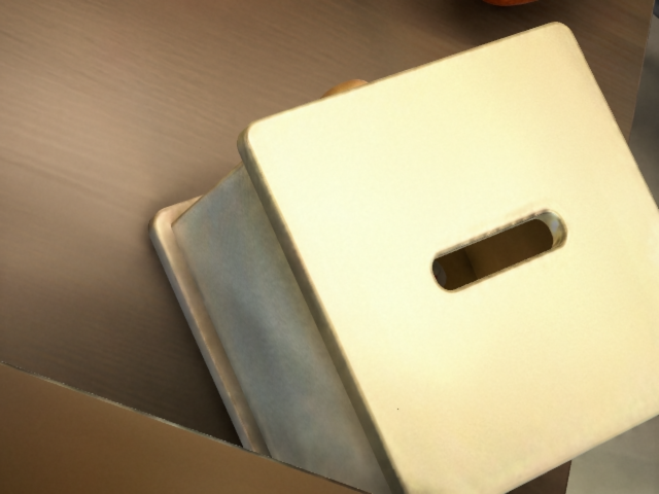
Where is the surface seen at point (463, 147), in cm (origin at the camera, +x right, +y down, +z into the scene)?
(4.8, -3.6, 55.9)

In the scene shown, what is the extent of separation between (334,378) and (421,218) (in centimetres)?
6.4

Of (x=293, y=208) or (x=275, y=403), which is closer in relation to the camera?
(x=293, y=208)

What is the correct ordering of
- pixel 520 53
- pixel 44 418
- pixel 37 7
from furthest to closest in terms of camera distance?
pixel 37 7, pixel 520 53, pixel 44 418

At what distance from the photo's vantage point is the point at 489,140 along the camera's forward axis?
1.853ft

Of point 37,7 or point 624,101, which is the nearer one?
point 37,7

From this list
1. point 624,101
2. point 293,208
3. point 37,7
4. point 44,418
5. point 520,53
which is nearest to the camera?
point 44,418

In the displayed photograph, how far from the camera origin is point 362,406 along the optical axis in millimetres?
515

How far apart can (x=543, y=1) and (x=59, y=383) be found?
0.368 metres

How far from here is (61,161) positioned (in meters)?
0.612

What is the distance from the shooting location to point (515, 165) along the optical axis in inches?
22.29

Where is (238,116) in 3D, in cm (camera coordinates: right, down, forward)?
(-3.8, -5.5, 65.0)

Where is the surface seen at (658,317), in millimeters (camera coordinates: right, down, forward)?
(121, 26, 572)

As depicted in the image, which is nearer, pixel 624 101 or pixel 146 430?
pixel 146 430

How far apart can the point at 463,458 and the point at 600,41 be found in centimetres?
29.1

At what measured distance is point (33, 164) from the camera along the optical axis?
0.607m

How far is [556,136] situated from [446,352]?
10.0 cm

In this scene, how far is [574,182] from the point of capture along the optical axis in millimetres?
574

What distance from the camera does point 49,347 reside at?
0.590 m

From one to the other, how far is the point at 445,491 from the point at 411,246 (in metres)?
0.085

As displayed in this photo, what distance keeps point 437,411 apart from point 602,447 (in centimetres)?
105.5

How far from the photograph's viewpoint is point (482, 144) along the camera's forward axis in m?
0.563

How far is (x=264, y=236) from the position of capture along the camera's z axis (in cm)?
54.9
